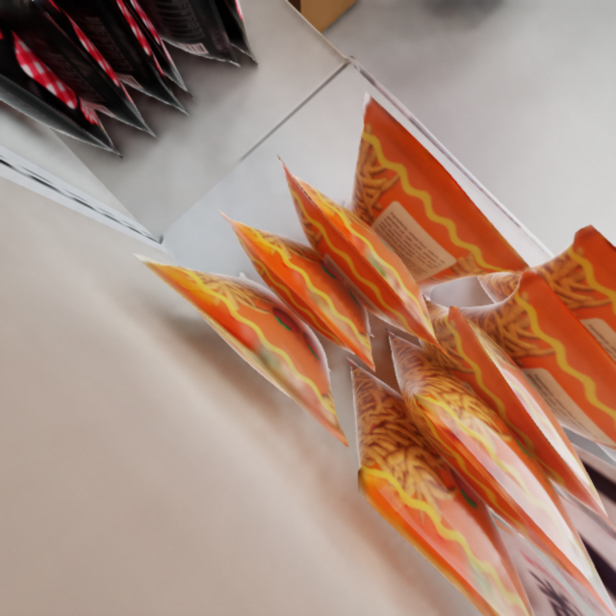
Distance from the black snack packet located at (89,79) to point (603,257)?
434 mm
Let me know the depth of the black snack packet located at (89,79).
196 mm
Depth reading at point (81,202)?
168 mm
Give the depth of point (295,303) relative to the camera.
138 mm
